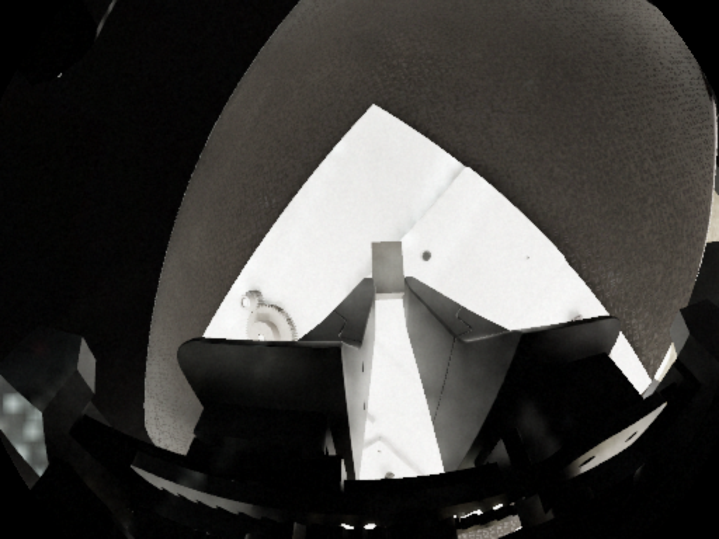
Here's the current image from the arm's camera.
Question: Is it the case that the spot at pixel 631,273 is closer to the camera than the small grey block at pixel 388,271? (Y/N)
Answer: N

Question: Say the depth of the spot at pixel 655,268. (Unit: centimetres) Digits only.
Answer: 14

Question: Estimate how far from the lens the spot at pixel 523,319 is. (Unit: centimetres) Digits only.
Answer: 19

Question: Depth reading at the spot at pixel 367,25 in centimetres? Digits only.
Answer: 24

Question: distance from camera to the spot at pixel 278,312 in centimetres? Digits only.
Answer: 26

